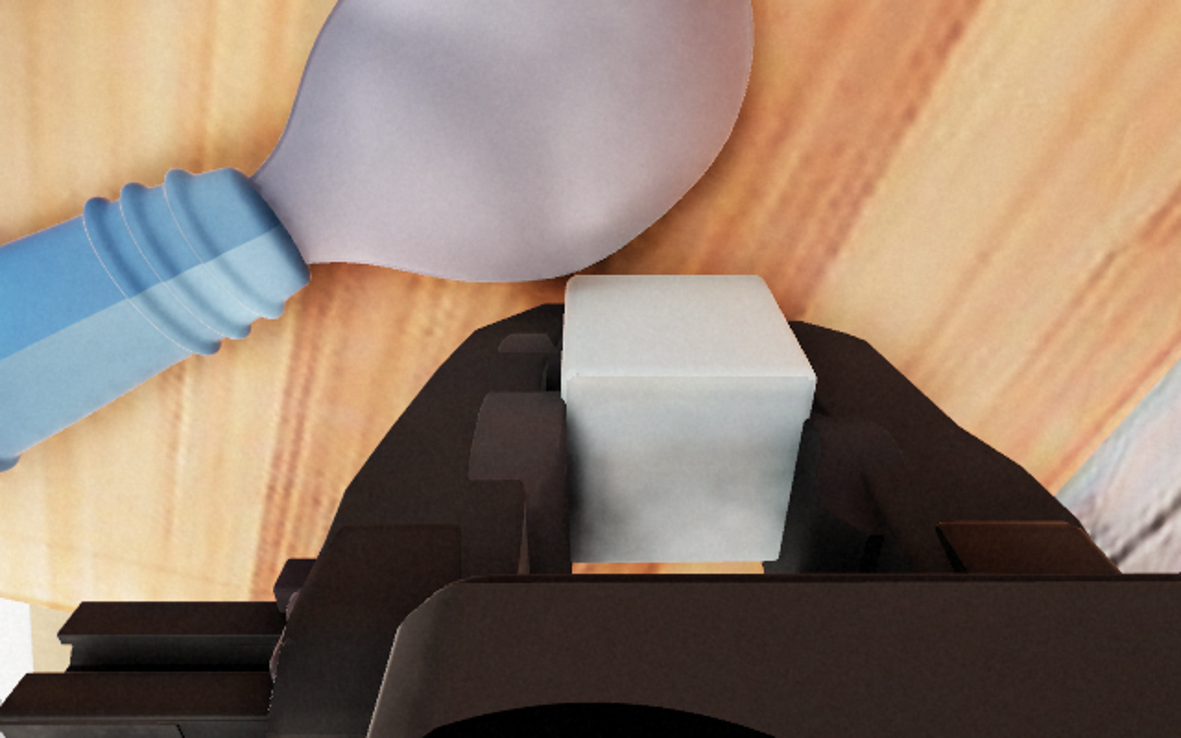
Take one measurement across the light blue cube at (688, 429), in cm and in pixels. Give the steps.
Physical size ≈ 3.3 cm
Edges: (688, 275), (688, 562)
Size in the image = 562 - 275 = 287 px
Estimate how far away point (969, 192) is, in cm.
8.2
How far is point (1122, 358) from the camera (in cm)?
9.3
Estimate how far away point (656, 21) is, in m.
0.062
